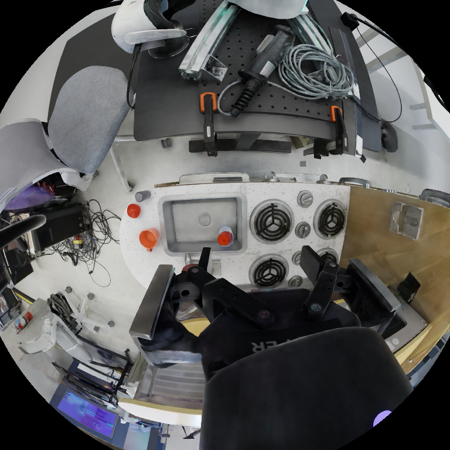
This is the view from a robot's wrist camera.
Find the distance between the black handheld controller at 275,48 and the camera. Approximately 191 mm.
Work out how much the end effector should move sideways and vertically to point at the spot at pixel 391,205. Right: 383 mm, then up: 30 mm.
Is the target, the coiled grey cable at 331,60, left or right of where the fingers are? Right.
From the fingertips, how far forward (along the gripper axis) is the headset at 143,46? Approximately 82 mm.
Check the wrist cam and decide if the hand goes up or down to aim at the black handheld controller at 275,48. Up.
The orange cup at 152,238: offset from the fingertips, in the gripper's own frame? Left: 253 mm, then down: 121 mm, then forward: 299 mm.
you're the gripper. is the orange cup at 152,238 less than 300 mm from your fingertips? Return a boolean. False
